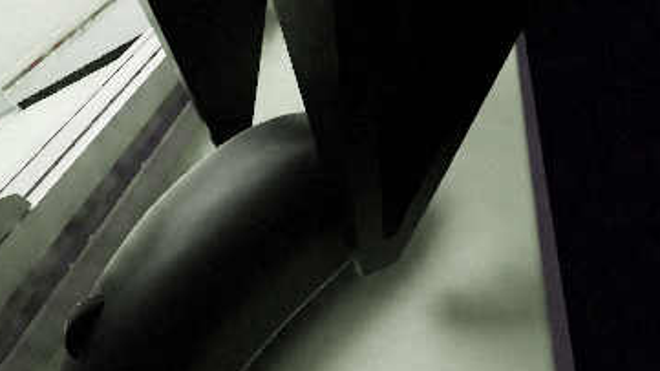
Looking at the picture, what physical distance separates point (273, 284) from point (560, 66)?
1356 millimetres

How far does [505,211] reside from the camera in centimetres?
10.6

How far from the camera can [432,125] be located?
3.26 inches

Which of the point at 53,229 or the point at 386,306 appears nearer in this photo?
the point at 386,306

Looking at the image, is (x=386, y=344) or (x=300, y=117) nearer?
(x=386, y=344)

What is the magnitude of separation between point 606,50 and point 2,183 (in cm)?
137.9

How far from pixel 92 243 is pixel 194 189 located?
9.4 centimetres

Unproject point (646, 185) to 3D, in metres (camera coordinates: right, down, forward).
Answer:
(0.640, -0.003, 0.873)

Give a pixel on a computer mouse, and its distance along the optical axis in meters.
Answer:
[267,253], 0.102 meters

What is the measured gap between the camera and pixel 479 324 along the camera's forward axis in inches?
3.61

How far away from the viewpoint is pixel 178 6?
0.468ft

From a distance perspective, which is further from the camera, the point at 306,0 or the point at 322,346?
the point at 322,346

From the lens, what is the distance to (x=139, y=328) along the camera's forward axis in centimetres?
10.2

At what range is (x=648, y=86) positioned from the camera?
3.348 feet

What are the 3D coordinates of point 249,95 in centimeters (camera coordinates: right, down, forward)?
(-3.1, -3.5, 16.4)

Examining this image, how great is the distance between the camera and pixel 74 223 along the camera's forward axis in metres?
0.19

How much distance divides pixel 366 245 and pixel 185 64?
0.327 ft

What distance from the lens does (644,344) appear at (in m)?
0.71
